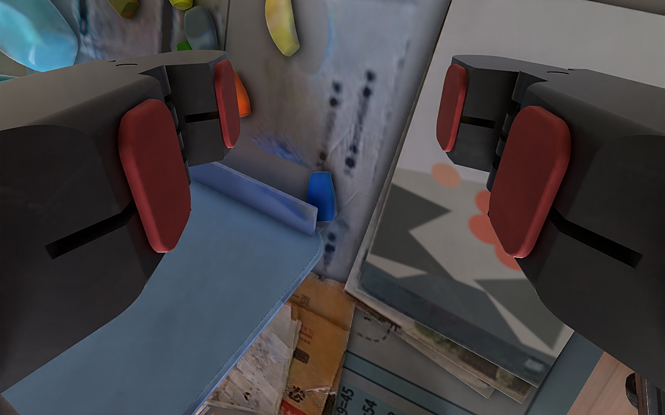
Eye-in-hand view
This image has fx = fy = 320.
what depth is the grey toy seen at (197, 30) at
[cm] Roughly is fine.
30 centimetres.
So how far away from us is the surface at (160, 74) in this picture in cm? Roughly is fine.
10 centimetres.
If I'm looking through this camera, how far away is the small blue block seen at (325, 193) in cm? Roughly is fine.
29 centimetres.
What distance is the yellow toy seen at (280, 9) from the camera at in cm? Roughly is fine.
27 centimetres.
